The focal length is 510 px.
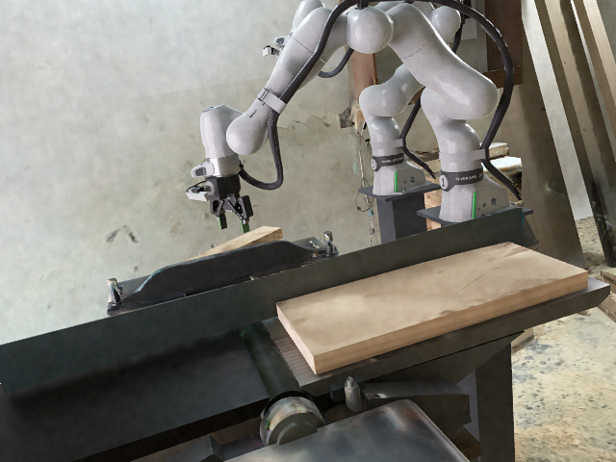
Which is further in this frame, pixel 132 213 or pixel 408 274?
pixel 132 213

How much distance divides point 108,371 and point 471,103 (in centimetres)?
103.5

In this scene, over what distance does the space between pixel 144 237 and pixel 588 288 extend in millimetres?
1727

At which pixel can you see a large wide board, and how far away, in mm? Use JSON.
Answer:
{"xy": [417, 301], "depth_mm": 970}

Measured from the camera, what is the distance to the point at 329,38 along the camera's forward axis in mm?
1231

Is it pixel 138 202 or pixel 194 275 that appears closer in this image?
pixel 194 275

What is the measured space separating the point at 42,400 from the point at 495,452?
142.1 cm

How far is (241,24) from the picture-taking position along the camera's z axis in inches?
83.07

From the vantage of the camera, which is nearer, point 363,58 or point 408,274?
point 408,274

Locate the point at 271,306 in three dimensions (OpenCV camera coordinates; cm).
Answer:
(-7.6, 15.9, 106.5)

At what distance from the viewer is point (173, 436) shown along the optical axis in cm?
77.3

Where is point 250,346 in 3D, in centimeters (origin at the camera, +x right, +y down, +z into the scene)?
(-11.1, 22.5, 98.5)

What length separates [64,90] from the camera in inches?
77.35

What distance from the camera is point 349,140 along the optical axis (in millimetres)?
2374

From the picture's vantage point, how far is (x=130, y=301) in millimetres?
1221

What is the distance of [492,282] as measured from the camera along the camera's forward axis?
1001 millimetres

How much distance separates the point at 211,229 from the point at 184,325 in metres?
1.28

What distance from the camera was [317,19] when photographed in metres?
1.22
